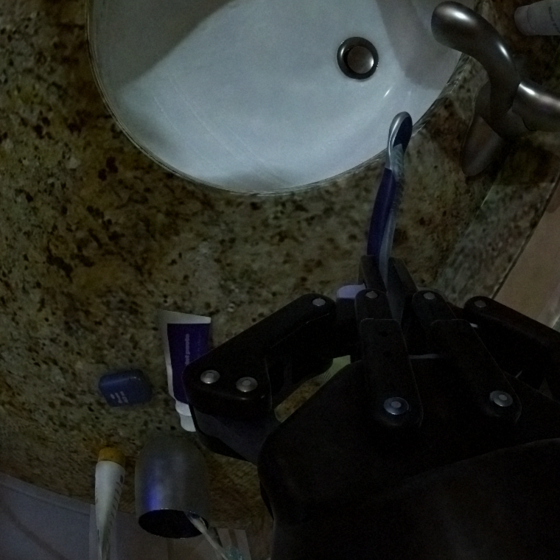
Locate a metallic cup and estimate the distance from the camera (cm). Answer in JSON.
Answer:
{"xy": [176, 466], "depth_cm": 33.5}

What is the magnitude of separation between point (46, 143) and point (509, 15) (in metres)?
0.465

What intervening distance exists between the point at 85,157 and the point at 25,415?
0.324 m

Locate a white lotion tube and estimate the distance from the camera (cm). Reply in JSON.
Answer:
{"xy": [112, 487], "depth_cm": 33.3}

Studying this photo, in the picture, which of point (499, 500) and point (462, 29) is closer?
point (499, 500)

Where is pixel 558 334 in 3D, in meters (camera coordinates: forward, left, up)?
(0.091, -0.091, -0.020)

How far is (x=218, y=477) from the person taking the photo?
445 mm

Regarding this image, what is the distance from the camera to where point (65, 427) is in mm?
361

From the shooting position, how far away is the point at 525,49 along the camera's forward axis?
10.33 inches

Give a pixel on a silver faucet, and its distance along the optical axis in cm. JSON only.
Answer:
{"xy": [495, 113], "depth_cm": 25.8}

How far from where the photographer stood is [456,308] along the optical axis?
4.79 inches

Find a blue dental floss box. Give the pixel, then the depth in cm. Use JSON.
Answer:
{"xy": [129, 385], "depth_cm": 32.8}

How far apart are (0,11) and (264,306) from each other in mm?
371

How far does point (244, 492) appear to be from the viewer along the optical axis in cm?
47.2

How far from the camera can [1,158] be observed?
0.229 m

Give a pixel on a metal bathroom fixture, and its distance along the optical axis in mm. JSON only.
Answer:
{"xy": [533, 99], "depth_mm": 216}

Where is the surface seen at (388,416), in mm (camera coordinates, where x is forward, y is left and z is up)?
(67, -22, -28)

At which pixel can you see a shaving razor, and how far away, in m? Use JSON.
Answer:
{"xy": [400, 135], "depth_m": 0.162}

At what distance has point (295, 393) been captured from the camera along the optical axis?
1.299 ft

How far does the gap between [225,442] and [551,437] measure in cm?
8.1

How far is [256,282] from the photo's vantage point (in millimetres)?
325

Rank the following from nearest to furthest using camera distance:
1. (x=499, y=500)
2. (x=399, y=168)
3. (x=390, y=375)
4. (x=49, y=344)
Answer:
(x=499, y=500), (x=390, y=375), (x=399, y=168), (x=49, y=344)

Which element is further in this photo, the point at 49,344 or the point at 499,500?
the point at 49,344
